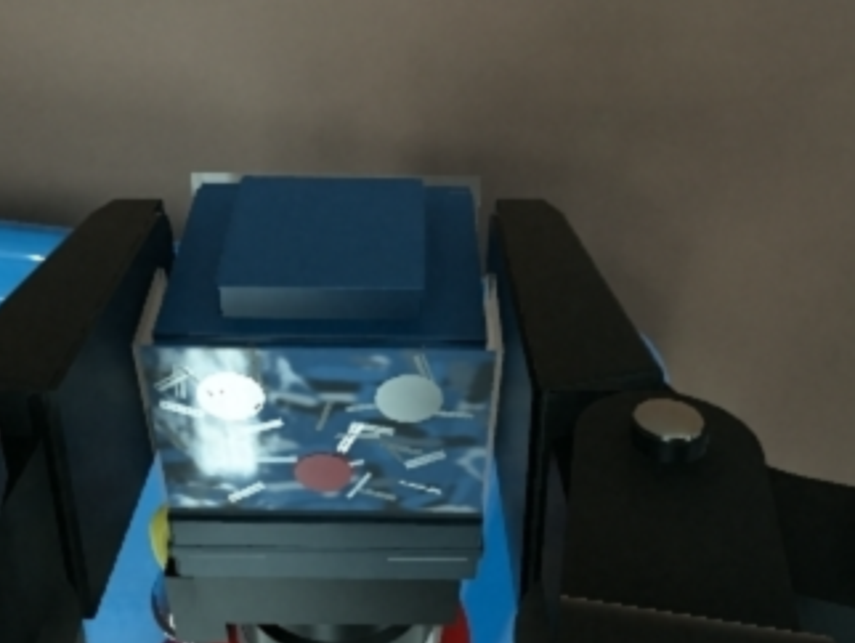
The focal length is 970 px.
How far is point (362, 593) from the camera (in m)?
0.112
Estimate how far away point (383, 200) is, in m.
0.104
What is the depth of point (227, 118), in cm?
23.4
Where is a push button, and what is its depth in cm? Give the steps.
Pixel: (343, 413)
Edge pixels: (154, 453), (490, 453)
Span in pixels = 490 - 154 = 336 px
Real span: about 3.4 cm
Depth = focal length * real span / span in pixels = 970 * 3.4 / 336 = 9.8 cm
